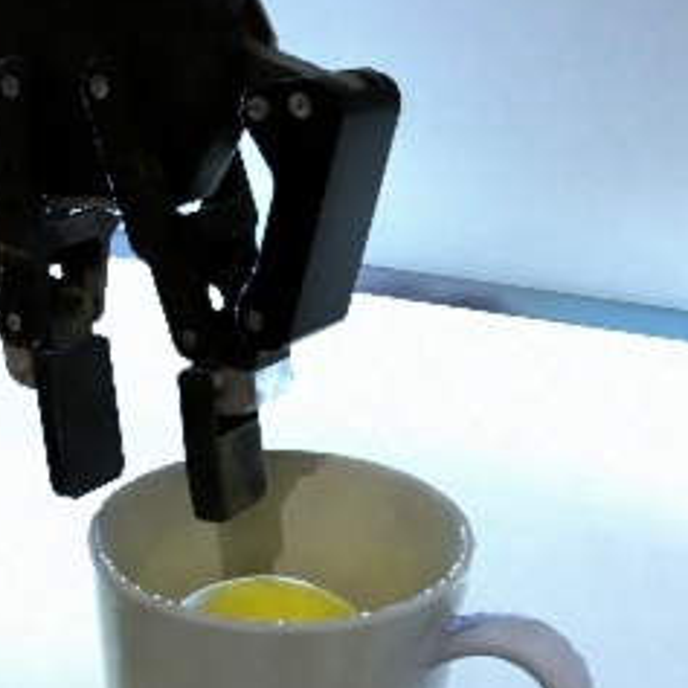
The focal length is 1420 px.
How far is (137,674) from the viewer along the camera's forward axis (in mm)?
315

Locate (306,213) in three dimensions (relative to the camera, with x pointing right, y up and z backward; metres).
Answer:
(-0.008, 0.026, -0.293)

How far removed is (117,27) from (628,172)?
0.39m

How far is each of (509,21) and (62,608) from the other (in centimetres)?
33.4

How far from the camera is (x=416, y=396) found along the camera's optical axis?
2.305 feet

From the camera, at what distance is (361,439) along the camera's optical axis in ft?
2.12

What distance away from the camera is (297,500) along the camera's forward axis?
0.38 metres

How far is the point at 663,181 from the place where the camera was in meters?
0.66

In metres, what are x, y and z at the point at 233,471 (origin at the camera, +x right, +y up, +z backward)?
(-0.026, -0.030, -0.334)

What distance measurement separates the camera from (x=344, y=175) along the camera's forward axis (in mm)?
295

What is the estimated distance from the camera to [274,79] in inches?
11.75

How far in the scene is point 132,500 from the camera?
1.172ft

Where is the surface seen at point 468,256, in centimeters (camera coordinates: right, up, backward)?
(6.1, 4.2, -69.4)

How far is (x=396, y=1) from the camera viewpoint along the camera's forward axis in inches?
26.29
